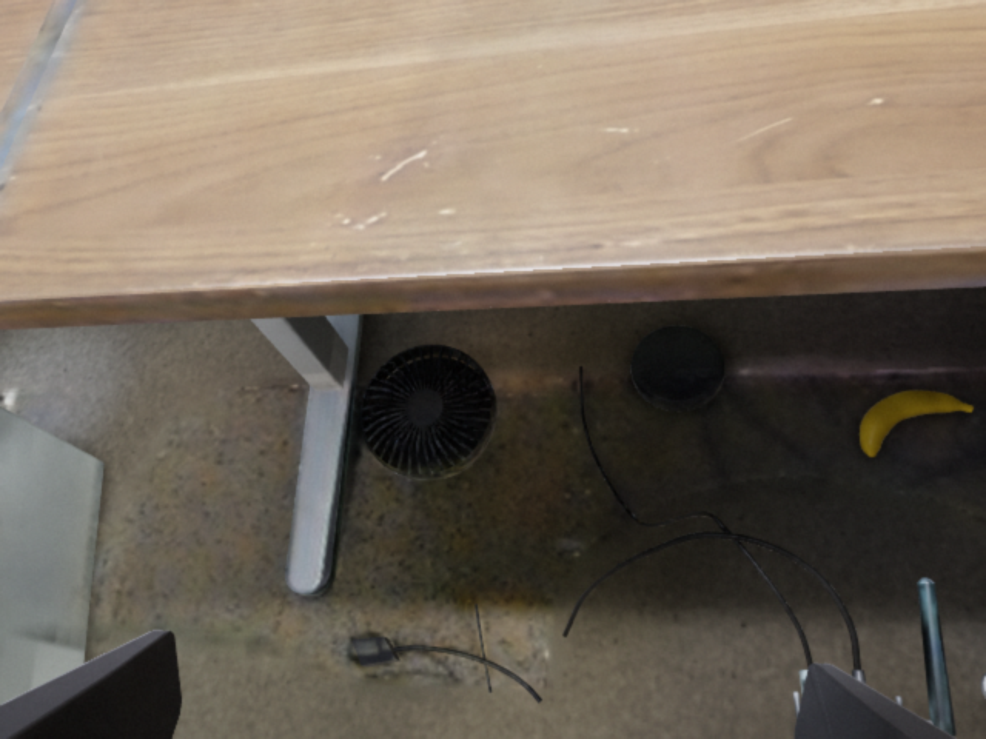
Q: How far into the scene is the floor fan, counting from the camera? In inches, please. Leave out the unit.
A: 45.9
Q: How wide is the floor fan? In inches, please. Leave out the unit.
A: 8.4
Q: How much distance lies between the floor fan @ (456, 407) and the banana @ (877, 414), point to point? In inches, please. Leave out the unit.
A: 23.5
